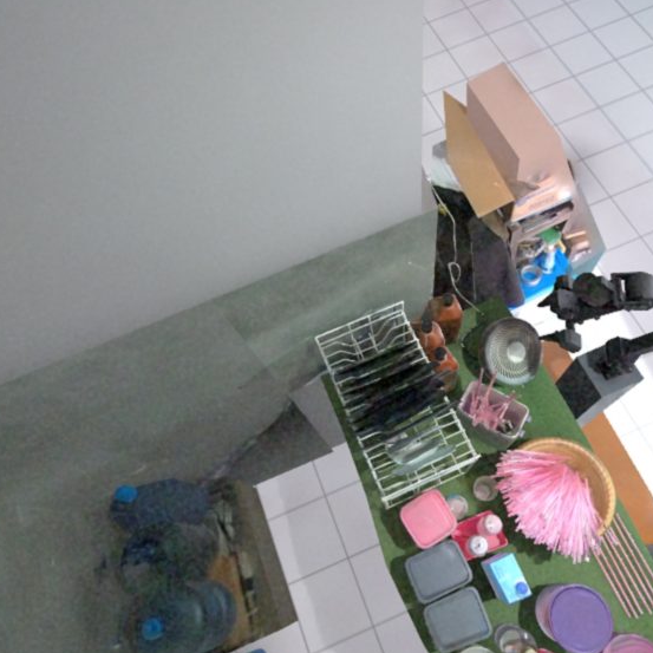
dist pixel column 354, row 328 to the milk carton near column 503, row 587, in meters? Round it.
Approx. 0.7 m

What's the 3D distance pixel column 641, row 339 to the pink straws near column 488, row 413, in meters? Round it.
Approx. 0.4 m

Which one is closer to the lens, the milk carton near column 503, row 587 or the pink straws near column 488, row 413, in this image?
The milk carton

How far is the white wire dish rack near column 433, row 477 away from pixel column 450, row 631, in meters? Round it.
Approx. 0.4 m

